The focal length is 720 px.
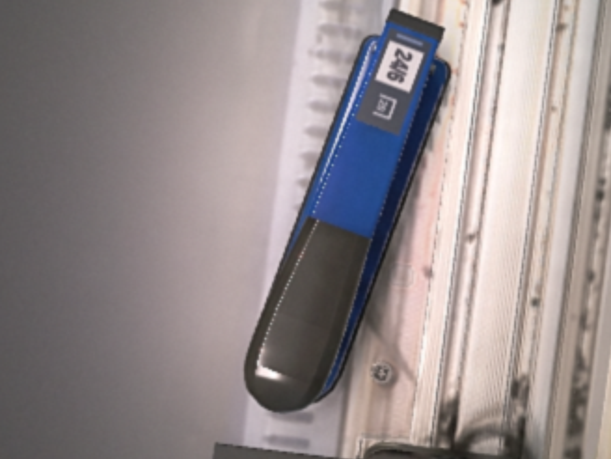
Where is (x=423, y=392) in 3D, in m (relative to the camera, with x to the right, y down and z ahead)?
(0.051, 0.070, 0.304)

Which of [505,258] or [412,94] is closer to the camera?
[412,94]

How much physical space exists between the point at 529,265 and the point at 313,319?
11.4 cm

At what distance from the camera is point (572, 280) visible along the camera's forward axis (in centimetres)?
32.1

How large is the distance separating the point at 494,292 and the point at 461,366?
36mm

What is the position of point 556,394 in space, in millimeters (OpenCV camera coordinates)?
(116, 77, 319)

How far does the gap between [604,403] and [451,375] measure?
68 mm

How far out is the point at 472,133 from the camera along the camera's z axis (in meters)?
0.309

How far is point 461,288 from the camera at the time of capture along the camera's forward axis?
306mm

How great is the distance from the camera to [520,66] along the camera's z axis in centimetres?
30.6

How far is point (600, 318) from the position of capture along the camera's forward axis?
1.044 feet

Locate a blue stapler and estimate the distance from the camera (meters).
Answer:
[371, 181], 0.257 meters

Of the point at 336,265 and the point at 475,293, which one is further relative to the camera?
the point at 475,293

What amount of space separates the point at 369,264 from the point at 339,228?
4.9 centimetres

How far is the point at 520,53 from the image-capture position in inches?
12.06

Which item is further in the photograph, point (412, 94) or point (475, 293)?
point (475, 293)

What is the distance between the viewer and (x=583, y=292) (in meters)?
0.320

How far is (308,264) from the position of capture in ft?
0.809
